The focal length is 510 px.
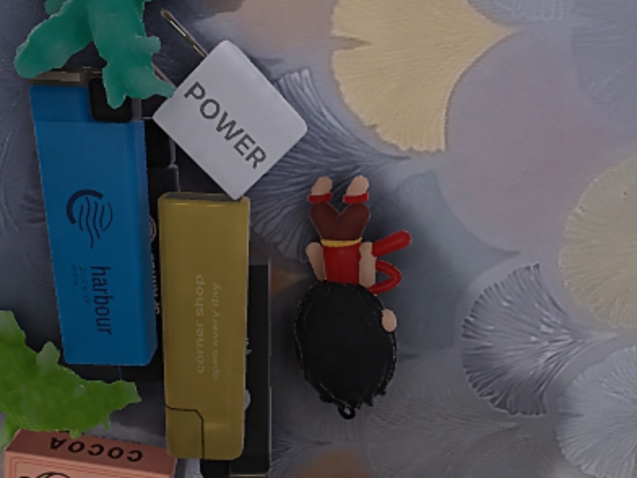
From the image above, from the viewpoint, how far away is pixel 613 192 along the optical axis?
0.530 feet

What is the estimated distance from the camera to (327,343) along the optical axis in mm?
144

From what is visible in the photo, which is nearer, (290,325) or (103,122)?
(103,122)

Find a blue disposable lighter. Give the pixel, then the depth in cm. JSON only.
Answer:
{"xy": [83, 181], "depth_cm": 12.6}

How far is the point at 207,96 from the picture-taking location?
119 millimetres

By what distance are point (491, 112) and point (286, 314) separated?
8.7cm

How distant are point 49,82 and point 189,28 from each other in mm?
40

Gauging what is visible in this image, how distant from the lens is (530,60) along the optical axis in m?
0.148

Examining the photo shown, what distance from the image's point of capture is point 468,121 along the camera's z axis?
0.152 metres

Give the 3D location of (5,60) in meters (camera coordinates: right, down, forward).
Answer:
(-0.085, -0.048, 0.138)

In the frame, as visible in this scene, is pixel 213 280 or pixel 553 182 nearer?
pixel 213 280

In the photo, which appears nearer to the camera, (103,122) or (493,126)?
(103,122)

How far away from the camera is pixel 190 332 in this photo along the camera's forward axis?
139mm

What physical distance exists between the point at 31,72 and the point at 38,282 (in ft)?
0.237

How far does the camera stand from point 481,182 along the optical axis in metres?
0.157

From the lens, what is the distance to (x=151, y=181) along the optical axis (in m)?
0.139

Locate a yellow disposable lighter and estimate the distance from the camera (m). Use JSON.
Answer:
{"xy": [195, 273], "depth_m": 0.134}

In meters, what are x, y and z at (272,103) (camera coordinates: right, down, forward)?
(-0.011, -0.031, 0.120)

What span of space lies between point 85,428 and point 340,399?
8.3cm

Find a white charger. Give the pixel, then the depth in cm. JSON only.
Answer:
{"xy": [215, 134], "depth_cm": 12.1}
